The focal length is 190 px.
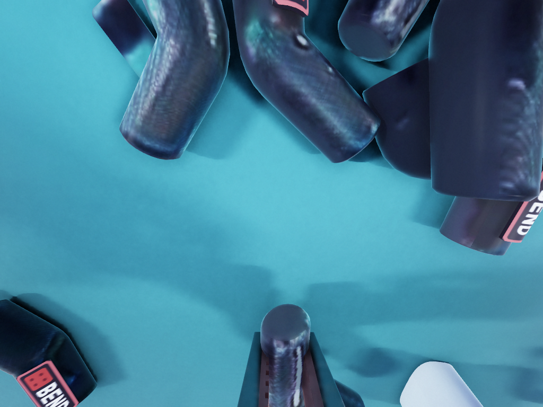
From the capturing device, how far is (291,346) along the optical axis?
0.074 meters

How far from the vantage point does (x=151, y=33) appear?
74 millimetres

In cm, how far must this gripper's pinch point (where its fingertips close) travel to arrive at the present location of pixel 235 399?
9.6

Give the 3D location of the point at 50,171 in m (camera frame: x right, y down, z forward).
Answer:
(-0.105, -0.015, 0.090)

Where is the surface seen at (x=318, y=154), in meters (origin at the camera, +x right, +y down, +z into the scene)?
(0.022, -0.023, 0.088)

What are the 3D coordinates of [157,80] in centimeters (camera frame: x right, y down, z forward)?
(-3.5, -3.8, 5.9)

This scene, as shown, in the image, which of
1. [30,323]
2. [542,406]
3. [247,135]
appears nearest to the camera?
[247,135]

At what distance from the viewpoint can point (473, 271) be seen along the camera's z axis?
0.353 ft

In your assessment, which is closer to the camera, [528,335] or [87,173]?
[87,173]

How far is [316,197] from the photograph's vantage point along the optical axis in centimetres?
9.4

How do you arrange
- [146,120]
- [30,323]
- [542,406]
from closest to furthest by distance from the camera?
[146,120] → [30,323] → [542,406]

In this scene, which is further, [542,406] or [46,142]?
[542,406]

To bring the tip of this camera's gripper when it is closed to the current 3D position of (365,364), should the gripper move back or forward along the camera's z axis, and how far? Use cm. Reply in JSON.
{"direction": "forward", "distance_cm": 4.0}

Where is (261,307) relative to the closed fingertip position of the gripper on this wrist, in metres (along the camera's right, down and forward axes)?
(-0.012, -0.009, 0.025)

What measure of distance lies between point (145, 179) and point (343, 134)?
0.090m

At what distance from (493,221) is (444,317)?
7.9cm

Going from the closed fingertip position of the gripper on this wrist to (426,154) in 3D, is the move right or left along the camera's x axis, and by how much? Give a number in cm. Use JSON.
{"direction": "right", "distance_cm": 4.8}

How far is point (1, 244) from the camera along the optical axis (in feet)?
0.336

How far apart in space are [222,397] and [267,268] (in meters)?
0.117

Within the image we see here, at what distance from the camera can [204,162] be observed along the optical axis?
8.9 centimetres

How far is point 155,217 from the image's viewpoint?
0.320 feet

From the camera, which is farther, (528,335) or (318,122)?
(528,335)

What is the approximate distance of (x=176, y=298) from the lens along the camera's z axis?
113mm

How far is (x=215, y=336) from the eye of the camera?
0.123 metres

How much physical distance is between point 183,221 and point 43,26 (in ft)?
0.300

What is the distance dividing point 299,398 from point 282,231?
7.5 cm

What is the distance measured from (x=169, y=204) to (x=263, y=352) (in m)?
0.080
